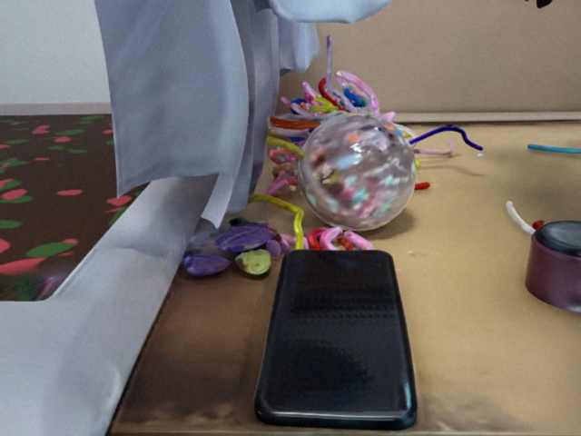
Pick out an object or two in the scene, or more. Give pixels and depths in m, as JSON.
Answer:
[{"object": "yellow green bent strand", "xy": [288, 205], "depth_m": 0.493}, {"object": "purple leaf", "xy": [246, 234], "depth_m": 0.460}, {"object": "black phone", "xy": [350, 344], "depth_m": 0.319}, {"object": "pale green leaf", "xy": [257, 261], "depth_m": 0.430}, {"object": "clear ball", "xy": [344, 184], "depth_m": 0.462}]

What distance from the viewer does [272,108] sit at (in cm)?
75.9

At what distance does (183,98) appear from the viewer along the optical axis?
1.120ft

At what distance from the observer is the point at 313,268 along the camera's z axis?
39.7cm

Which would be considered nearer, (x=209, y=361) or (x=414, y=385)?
(x=414, y=385)

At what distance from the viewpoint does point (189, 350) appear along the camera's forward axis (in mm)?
338

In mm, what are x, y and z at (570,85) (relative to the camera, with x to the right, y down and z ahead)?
(506, -239, 1033)

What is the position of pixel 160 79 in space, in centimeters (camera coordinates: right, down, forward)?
(-7.6, -8.1, 33.5)

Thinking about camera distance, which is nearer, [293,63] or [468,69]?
[293,63]

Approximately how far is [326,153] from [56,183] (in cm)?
32.9

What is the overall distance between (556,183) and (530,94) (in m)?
0.452

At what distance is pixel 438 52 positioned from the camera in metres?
1.020

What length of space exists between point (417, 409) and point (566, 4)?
955 millimetres

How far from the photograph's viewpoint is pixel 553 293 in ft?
1.242

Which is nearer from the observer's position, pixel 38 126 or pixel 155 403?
pixel 155 403

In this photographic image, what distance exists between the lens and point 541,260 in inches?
15.08

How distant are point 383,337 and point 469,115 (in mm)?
785

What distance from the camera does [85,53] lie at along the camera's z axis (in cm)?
108.4
